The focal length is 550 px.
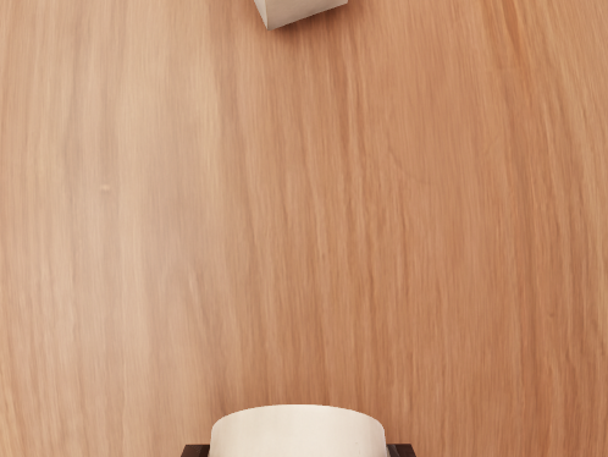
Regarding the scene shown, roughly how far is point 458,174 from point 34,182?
14.4cm

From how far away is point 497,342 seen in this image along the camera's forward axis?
0.577 ft

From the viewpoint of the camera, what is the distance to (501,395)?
6.89 inches

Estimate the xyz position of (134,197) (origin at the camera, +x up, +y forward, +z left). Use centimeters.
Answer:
(1.1, 17.6, 5.5)

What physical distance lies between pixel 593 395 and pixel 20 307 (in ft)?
0.681

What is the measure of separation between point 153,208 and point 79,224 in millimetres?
26

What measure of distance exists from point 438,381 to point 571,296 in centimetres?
5.6

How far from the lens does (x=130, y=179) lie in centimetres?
17.6

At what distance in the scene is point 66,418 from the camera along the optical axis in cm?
17.2

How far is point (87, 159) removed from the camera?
0.176m

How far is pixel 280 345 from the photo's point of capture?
0.573 feet

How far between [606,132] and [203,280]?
152mm

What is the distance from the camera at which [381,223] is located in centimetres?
17.7

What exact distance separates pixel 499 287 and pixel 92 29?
0.167 metres

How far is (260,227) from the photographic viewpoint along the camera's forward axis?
0.578ft

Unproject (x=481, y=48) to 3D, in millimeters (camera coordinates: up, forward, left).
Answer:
(63, 180, -62)

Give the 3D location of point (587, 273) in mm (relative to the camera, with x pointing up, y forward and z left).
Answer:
(-15, 177, -100)

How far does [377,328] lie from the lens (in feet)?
0.575
